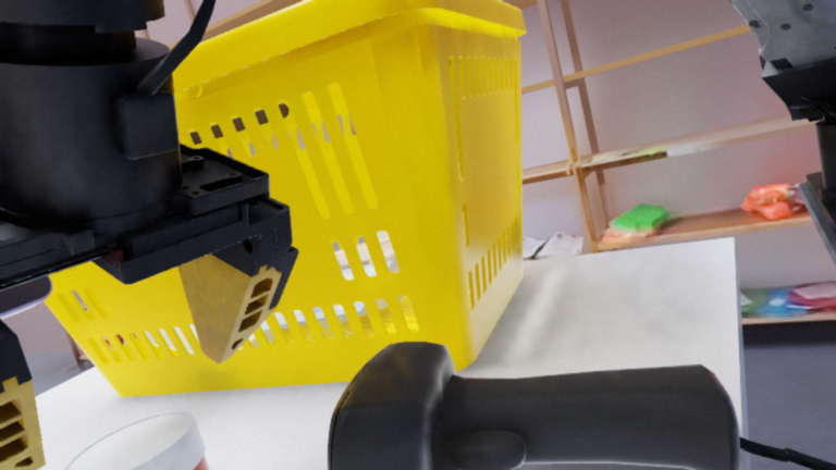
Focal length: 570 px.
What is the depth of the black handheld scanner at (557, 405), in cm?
20.0
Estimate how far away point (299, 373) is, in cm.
40.2
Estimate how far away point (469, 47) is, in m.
0.350
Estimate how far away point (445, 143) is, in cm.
31.2
